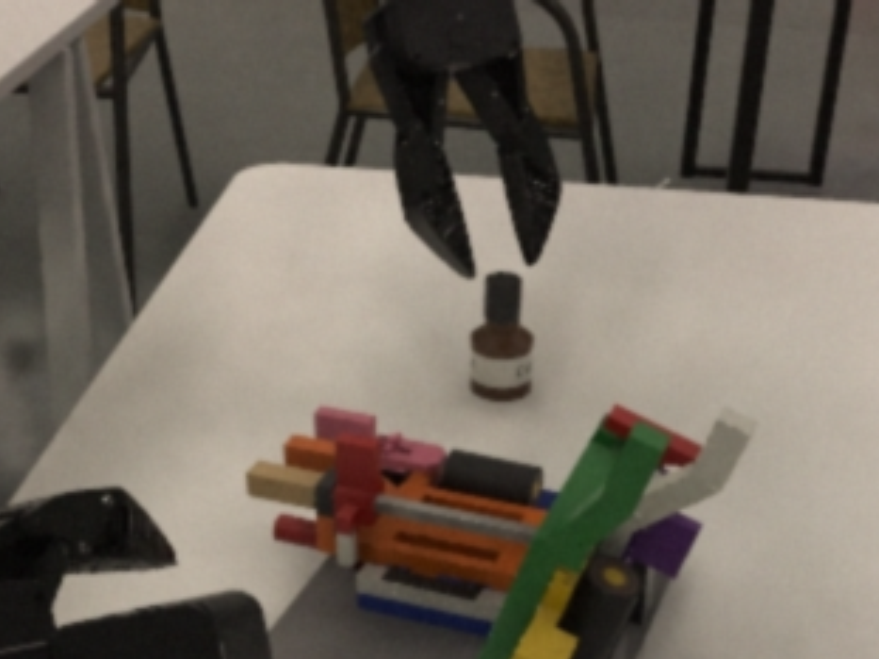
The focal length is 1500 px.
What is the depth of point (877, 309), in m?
1.115
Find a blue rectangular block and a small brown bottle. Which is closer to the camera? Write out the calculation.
Blue rectangular block: at (371, 598), depth ≈ 73.2 cm
Small brown bottle: at (498, 287), depth ≈ 92.4 cm
Depths: 73.2 < 92.4
Closer: blue rectangular block
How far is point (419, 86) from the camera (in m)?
0.910
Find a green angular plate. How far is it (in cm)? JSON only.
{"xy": [583, 516], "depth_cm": 55.4}
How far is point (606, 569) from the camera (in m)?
0.588
